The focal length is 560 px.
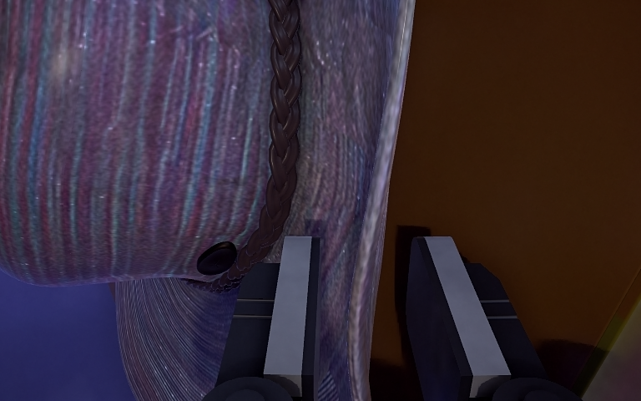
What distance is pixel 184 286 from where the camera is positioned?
10.62 inches

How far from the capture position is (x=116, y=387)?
0.382 meters

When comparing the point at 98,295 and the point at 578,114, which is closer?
the point at 578,114

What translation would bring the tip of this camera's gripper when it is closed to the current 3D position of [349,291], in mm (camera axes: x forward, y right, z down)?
(47, -1, 6)

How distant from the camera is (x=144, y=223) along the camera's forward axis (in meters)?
0.162

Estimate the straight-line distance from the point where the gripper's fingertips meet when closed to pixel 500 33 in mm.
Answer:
59

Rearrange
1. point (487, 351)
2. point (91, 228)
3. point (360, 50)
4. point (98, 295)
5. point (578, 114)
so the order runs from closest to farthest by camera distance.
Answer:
point (487, 351) < point (578, 114) < point (360, 50) < point (91, 228) < point (98, 295)

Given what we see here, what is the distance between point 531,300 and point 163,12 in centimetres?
11.2

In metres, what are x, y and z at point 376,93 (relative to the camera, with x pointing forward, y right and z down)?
(0.131, 0.013, -0.025)

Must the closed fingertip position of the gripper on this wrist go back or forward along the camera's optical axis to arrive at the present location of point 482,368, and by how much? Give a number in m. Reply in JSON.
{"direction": "back", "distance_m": 0.030}

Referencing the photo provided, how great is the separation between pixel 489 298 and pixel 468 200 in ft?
0.106

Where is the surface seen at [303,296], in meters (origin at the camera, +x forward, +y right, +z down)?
(0.088, -0.003, 0.015)

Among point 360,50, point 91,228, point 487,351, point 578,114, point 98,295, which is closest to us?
point 487,351

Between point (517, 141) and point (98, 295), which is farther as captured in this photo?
point (98, 295)

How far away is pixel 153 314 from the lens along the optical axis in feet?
0.980

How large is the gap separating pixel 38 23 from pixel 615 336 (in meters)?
0.142

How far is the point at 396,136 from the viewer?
0.087 metres

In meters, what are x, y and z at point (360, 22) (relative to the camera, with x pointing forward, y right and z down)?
(0.135, 0.010, -0.042)

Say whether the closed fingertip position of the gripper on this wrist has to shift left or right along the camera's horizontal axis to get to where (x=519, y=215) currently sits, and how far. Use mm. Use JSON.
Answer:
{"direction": "right", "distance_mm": 30}

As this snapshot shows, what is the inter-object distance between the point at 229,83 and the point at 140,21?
0.027 meters

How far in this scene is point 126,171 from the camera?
15.1 cm

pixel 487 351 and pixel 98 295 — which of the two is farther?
pixel 98 295

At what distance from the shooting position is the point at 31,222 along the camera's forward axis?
15.3 cm

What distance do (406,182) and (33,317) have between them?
0.379 meters

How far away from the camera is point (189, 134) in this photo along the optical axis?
15.2cm

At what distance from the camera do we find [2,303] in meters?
0.427
